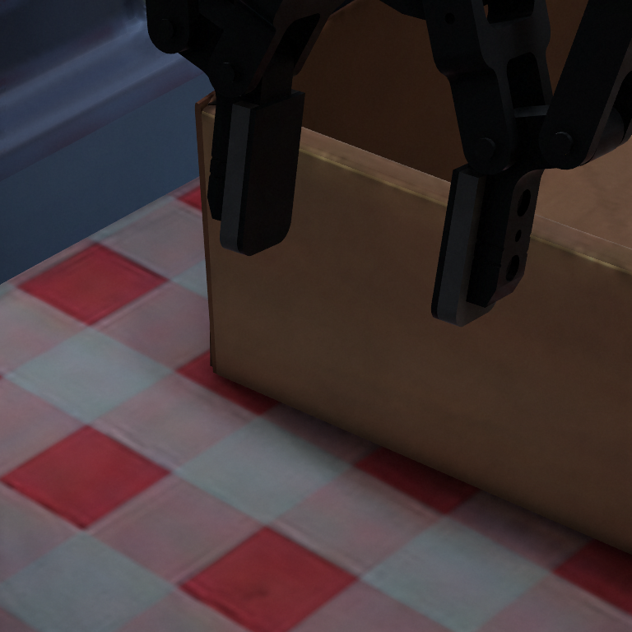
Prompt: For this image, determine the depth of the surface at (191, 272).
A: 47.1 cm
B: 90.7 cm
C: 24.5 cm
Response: B

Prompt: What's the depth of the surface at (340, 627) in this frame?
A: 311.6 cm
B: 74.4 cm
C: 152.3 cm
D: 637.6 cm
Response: B

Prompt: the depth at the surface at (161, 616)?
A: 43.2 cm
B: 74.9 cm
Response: B

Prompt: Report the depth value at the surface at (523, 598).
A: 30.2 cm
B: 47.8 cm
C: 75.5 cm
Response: C

